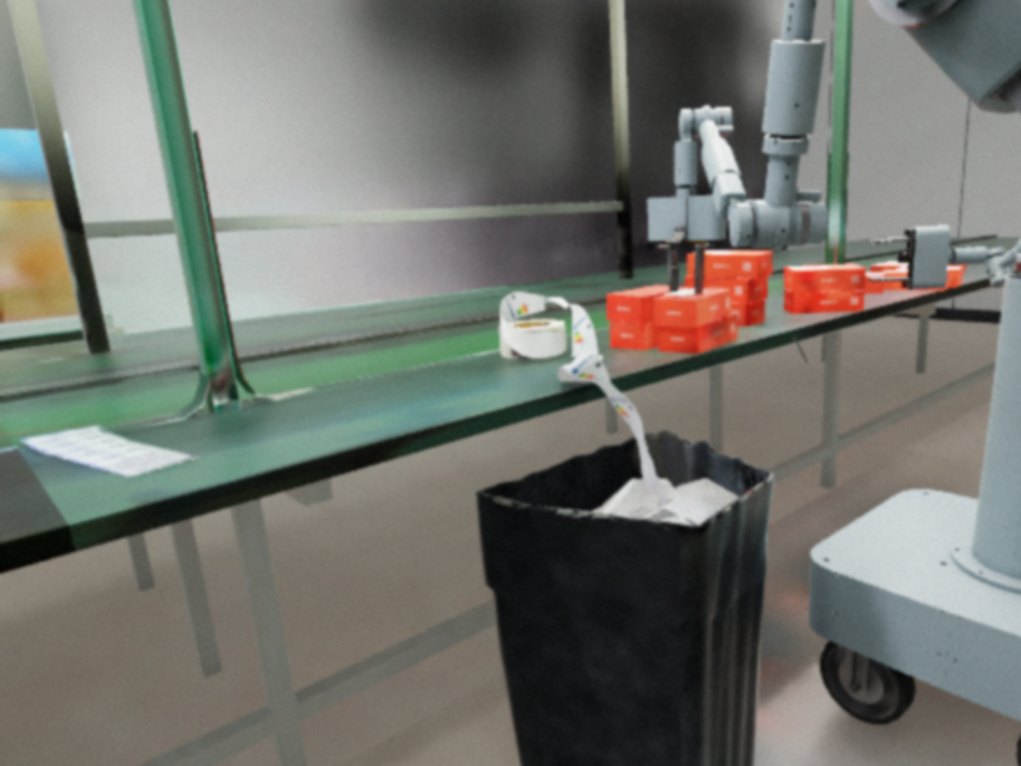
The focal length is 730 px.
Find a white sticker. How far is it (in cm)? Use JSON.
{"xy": [93, 450], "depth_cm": 98.3}
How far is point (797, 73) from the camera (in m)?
1.01
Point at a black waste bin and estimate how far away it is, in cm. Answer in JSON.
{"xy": [647, 598], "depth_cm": 106.3}
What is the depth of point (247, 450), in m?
0.96
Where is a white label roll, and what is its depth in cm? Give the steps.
Pixel: (520, 344)
Edge pixels: (501, 325), (591, 325)
Apparent size = 591 - 501 = 90 px
Physical size ≈ 18.3 cm
Distance = focal length × physical size / apparent size = 730 × 18.3 / 90 = 148.4 cm
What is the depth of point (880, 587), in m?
1.24
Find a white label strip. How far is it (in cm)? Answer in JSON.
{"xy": [596, 370], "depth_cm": 116.7}
